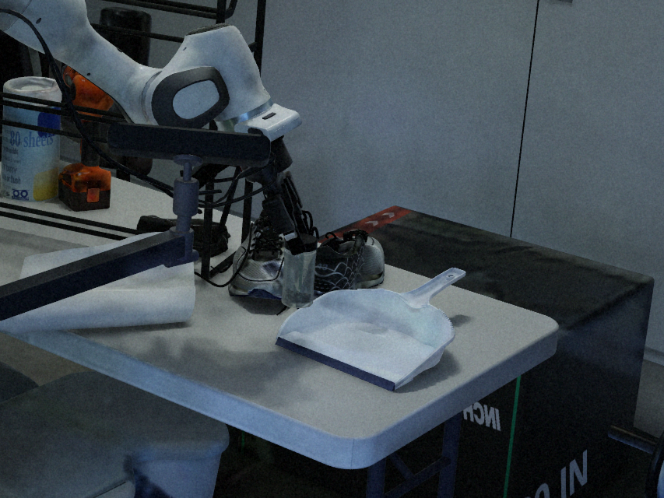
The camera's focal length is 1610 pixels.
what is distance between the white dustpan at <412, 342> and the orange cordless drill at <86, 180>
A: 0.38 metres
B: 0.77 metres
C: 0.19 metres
B

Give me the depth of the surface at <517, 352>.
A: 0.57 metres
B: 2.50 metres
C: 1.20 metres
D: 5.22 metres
B

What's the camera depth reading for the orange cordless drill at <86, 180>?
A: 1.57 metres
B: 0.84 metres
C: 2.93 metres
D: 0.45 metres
C

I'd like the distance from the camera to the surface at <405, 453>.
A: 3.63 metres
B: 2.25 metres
A

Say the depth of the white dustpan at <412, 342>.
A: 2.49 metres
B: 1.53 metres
A

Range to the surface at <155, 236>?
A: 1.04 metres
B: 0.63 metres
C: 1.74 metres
C

